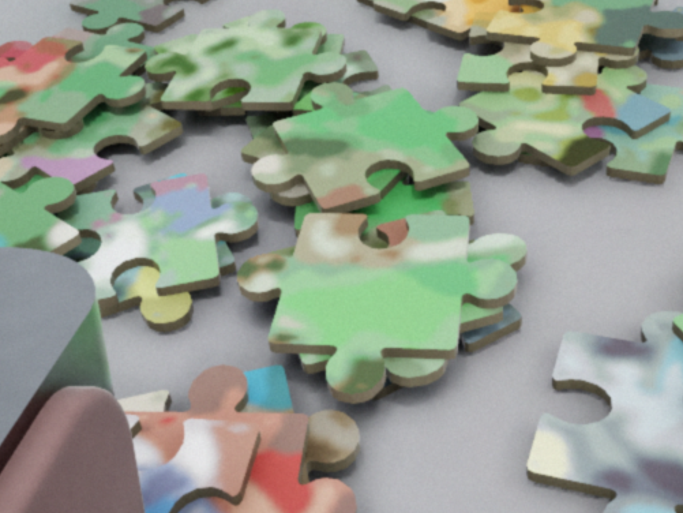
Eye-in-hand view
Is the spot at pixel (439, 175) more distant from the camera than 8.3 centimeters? yes
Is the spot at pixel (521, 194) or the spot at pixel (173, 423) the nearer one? the spot at pixel (173, 423)
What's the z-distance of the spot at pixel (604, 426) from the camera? 12.1 centimeters
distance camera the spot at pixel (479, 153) 16.5 centimeters
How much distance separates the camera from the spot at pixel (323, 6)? 22.1 centimeters
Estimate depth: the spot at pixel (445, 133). 16.3 centimeters
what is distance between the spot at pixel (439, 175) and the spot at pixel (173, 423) 5.7 centimeters
